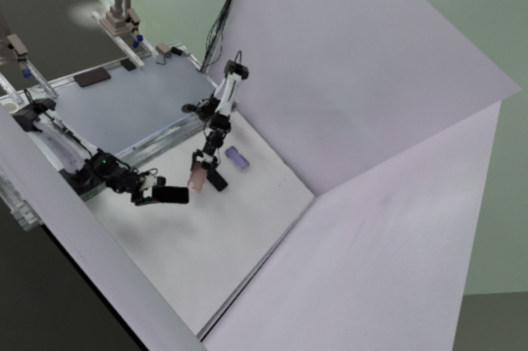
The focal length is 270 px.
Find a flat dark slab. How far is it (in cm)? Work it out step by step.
Location: (102, 73)
Edges: (76, 82), (107, 72)
Size in pixels = √((107 - 76)² + (82 - 72)²) = 33 px
Actual size ≈ 16.5 cm
Depth = focal length · actual size / size in pixels = 270 · 16.5 / 33 = 135.0 cm
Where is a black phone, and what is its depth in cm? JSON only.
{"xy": [163, 192], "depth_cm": 104.9}
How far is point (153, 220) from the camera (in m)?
1.175
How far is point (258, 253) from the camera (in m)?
1.291
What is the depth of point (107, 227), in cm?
109.1
